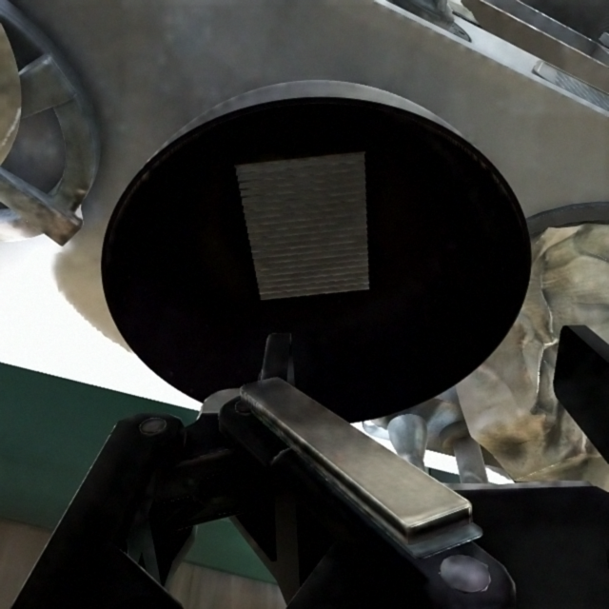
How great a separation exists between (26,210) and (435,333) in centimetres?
21.0

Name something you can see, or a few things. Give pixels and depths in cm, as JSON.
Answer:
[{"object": "grey ridged block", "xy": [282, 199], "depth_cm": 26.2}, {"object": "sink basin", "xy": [535, 223], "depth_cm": 31.7}]

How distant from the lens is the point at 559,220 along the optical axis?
1.037 feet

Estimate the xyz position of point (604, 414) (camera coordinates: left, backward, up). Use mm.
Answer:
(-70, -134, -26)

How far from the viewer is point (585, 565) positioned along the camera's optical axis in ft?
0.256

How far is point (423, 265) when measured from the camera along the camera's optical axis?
29.1 cm

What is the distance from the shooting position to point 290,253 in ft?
0.925

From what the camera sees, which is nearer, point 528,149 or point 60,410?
point 528,149

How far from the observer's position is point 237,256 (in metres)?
0.296

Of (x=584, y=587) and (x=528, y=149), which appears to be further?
(x=528, y=149)

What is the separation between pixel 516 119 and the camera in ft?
0.914

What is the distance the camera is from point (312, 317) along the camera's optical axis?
315 mm

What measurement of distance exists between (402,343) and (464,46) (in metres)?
0.144

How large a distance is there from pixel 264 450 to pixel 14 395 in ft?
4.425

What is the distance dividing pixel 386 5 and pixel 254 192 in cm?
9.8

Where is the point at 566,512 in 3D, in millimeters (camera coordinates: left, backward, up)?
(-40, -88, -32)

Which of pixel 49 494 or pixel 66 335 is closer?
pixel 66 335

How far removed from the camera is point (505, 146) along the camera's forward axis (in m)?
0.288
